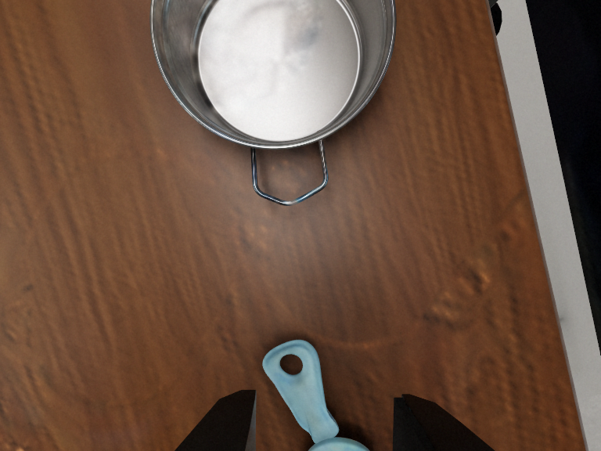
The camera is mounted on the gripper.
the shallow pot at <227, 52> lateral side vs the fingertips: left
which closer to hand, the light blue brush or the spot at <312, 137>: light blue brush
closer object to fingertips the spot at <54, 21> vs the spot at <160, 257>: spot at <160, 257>
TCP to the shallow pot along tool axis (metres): 0.070
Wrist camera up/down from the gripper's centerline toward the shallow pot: up
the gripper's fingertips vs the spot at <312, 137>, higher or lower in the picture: lower
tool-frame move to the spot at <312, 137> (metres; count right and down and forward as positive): -0.002, -0.096, 0.044
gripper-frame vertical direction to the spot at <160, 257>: up
